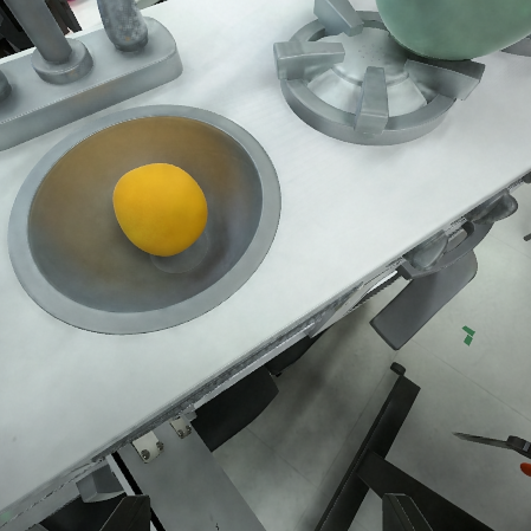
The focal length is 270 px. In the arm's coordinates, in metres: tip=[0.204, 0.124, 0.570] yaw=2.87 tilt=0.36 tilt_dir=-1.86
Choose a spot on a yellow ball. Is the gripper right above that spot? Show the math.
Yellow ball: pixel (154, 212)
Going straight down, the gripper lands at: (267, 401)
Offset right in the picture ≈ -0.073 m
Offset up in the picture ≈ 0.139 m
Picture right, in the arm's axes = (cos(yaw), sin(yaw)) = (cos(2.87), sin(2.87)) = (-0.963, 0.268)
Picture up, in the arm's axes = (-sin(yaw), cos(yaw)) = (-0.268, -0.963)
Move = offset right × picture right + offset up × picture up = -0.073 × (-0.963, 0.268) + 0.139 × (-0.268, -0.963) = (0.033, -0.153) m
Target = tip + move = (0.204, 0.124) + (0.033, -0.153) = (0.237, -0.029) m
Distance to move = √(0.033² + (-0.153)²) = 0.157 m
Lined up (within 0.02 m)? 0.157 ≥ 0.02, so no
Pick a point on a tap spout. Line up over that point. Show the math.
Tap spout: pixel (46, 31)
Going straight down, the gripper lands at: (267, 401)
Offset right in the picture ≈ -0.133 m
Offset up in the picture ≈ 0.236 m
Picture right, in the arm's axes = (cos(yaw), sin(yaw)) = (cos(2.87), sin(2.87)) = (-0.963, 0.268)
Picture up, in the arm's axes = (-sin(yaw), cos(yaw)) = (-0.268, -0.963)
Move = offset right × picture right + offset up × picture up = -0.133 × (-0.963, 0.268) + 0.236 × (-0.268, -0.963) = (0.065, -0.263) m
Target = tip + move = (0.204, 0.124) + (0.065, -0.263) = (0.269, -0.139) m
Distance to move = √(0.065² + (-0.263)²) = 0.271 m
Lined up already (within 0.02 m)? 0.271 ≥ 0.02, so no
